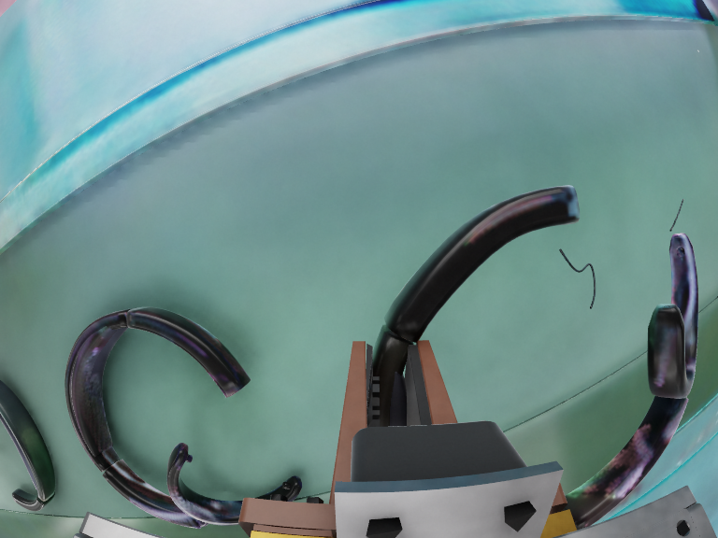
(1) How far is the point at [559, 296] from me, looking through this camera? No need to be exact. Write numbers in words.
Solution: twenty-two centimetres
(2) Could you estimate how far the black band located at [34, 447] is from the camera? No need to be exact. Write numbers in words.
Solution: twenty centimetres
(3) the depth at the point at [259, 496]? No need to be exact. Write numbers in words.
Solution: twenty-two centimetres
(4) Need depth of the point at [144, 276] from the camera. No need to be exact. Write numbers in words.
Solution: twenty-two centimetres
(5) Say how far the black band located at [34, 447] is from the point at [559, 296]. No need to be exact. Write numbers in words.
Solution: forty-six centimetres
